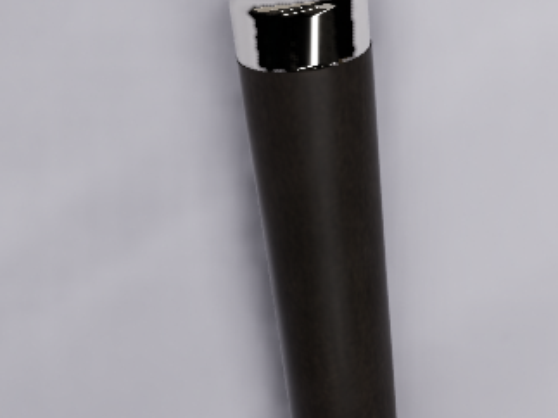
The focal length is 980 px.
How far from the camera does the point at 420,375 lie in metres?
0.183

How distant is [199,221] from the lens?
164mm

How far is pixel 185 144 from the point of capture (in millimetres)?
157

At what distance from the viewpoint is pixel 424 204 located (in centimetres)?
16.7

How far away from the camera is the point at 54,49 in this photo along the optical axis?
0.484 feet

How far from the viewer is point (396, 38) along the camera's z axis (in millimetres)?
153

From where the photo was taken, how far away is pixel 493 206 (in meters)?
0.168

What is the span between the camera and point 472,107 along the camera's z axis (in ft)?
0.524

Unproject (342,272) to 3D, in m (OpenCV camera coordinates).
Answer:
(0.010, 0.010, 0.146)

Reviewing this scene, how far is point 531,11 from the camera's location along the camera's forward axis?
15.3 centimetres
